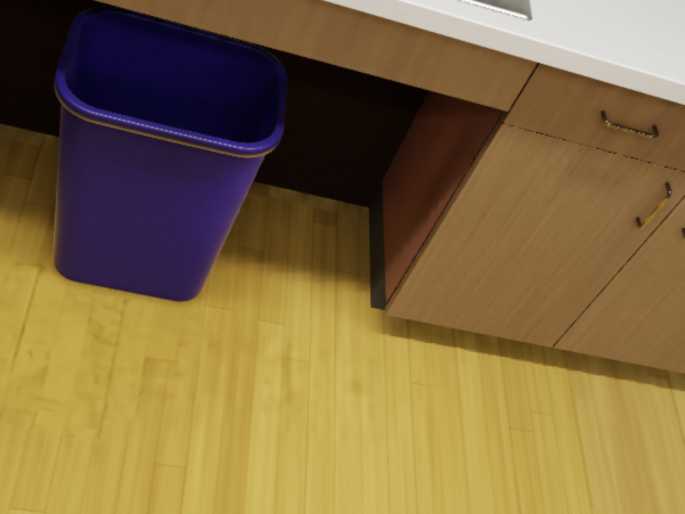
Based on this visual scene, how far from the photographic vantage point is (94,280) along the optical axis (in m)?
1.938

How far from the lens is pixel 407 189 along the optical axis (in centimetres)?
205.9

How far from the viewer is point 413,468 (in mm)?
1926

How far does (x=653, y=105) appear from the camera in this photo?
5.173 feet

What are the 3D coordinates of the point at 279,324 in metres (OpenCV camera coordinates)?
(-0.133, 0.144, 2.044)

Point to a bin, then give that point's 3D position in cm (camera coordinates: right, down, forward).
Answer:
(137, 120), at (-33.3, -22.2, 156.2)

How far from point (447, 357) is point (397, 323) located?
0.447 ft

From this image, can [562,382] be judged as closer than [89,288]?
No

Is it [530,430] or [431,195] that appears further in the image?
[530,430]

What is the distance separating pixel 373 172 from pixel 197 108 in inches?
20.83

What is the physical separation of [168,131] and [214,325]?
1.790 ft

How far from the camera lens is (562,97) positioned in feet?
5.135

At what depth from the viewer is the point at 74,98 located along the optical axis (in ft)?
5.074

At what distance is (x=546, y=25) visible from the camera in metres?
1.468

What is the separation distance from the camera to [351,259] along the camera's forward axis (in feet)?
7.295

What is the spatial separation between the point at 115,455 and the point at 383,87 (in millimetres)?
931

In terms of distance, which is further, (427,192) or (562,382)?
(562,382)

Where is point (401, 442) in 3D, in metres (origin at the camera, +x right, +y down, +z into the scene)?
(0.122, 0.382, 1.956)
